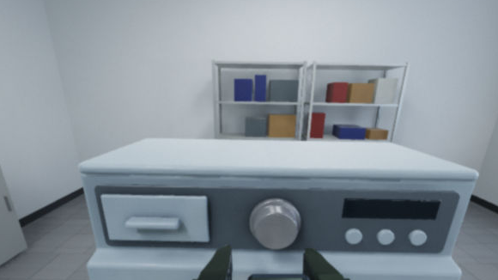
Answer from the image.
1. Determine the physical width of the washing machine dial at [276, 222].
4.8 cm
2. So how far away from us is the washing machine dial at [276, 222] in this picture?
19.4 cm
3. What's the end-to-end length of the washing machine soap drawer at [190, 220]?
10.0 cm
